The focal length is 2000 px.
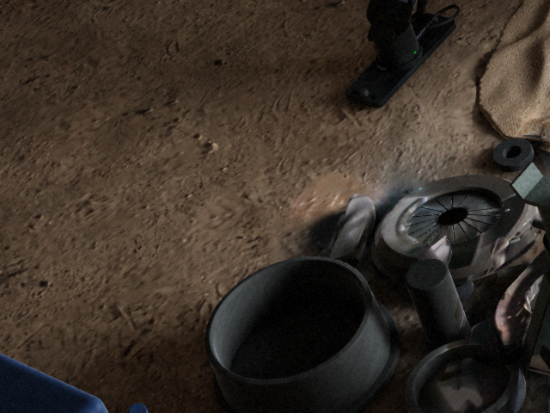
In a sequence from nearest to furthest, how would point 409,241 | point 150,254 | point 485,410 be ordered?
point 485,410, point 409,241, point 150,254

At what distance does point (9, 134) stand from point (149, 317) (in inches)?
22.29

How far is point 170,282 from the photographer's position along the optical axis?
2.78 metres

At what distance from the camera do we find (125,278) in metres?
2.82

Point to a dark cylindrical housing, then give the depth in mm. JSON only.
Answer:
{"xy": [299, 309], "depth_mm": 2643}

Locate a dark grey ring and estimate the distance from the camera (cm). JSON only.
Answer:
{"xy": [512, 143], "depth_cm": 274.7}

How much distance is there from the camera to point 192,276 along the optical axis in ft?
9.09

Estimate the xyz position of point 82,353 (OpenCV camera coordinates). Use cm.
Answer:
(-26.3, 20.0, 272.8)

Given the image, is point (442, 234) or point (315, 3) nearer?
point (442, 234)

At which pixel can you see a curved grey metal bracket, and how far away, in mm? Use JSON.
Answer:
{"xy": [357, 234], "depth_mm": 2688}

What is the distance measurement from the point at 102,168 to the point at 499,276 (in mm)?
731

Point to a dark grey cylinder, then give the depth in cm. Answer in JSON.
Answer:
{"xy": [430, 299], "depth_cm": 245.1}

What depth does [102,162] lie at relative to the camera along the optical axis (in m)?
3.04

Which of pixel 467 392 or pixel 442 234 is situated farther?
pixel 442 234

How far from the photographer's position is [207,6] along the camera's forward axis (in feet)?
10.70

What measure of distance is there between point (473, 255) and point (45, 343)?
627mm

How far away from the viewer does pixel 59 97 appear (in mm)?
3206

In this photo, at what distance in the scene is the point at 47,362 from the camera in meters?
2.74

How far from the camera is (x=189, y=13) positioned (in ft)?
10.71

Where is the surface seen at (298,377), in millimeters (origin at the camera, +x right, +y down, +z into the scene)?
(29, 208, 2440)

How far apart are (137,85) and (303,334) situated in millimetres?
708
